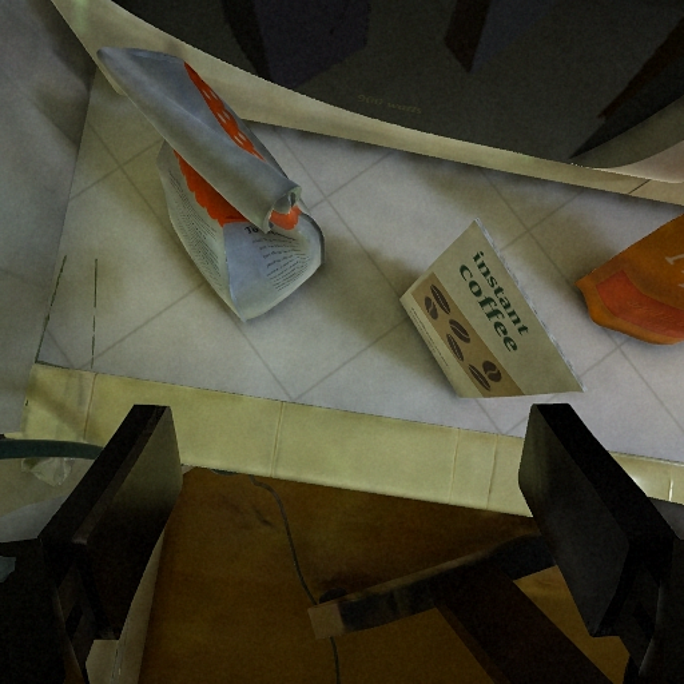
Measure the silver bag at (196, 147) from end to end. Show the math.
Physical size ≈ 16.2 cm
Edges: (130, 48), (292, 291)
Size in the image = √((292 - 130)² + (291 - 48)²) = 292 px
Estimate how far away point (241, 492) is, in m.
1.23
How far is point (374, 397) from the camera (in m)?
0.36
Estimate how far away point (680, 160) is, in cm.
26.0
